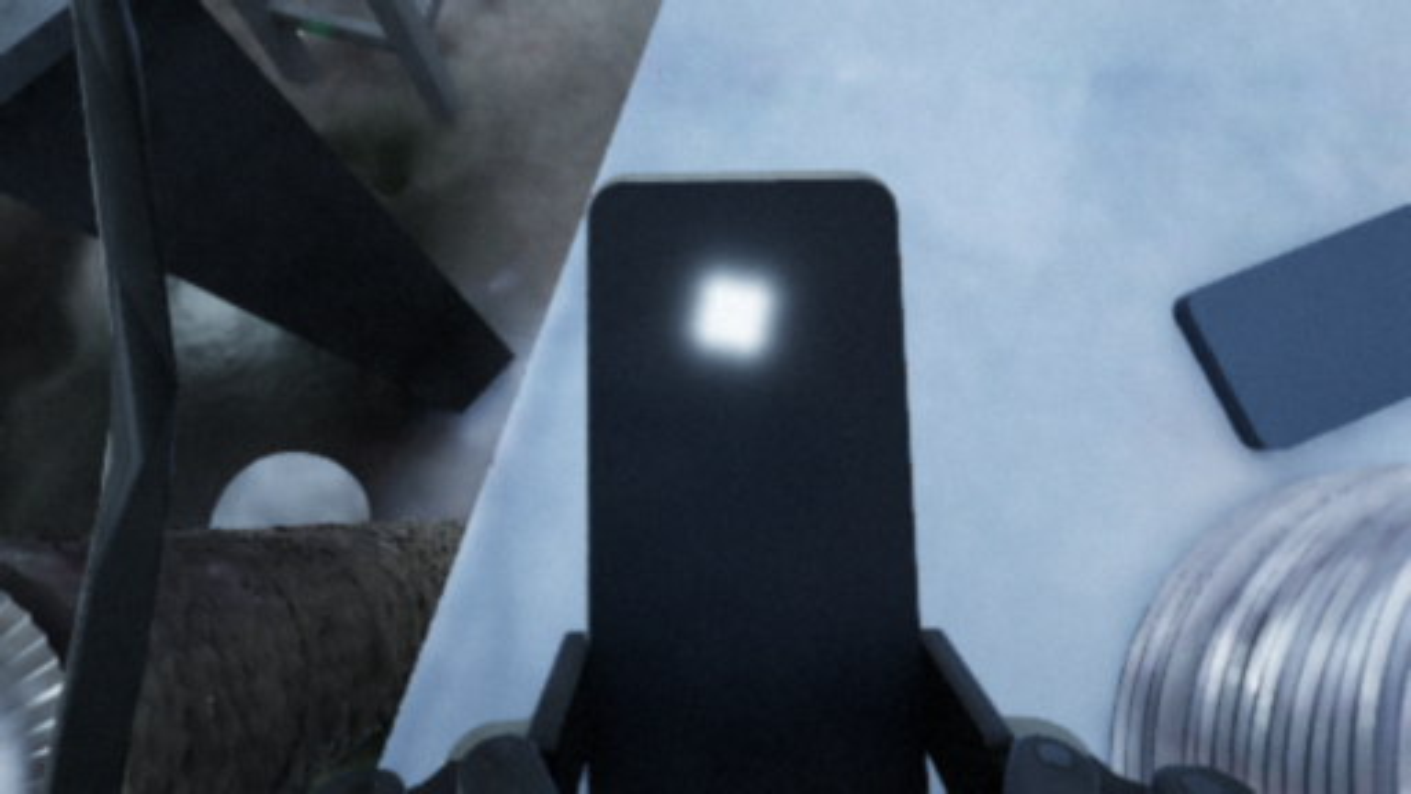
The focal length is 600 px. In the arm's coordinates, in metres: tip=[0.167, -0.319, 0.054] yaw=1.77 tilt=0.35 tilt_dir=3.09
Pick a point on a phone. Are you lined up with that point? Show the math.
Phone: pixel (1282, 334)
Where the gripper would land: (717, 601)
Offset right in the picture ≈ 0.209 m
Offset up in the picture ≈ 0.097 m
Picture right, in the arm's axes = (cos(yaw), sin(yaw)) = (cos(1.77), sin(1.77)) = (-0.198, 0.980)
Picture up, in the arm's axes = (-sin(yaw), cos(yaw)) = (-0.980, -0.198)
Move = offset right · picture right + offset up · picture up = 0.209 · (-0.198, 0.980) + 0.097 · (-0.980, -0.198) = (-0.136, 0.186) m
Target = tip + move = (0.167, -0.319) + (-0.136, 0.186) = (0.031, -0.133) m
Distance to move = √((-0.136)² + 0.186²) = 0.230 m
Lined up (within 0.02 m)? 0.230 ≥ 0.02, so no
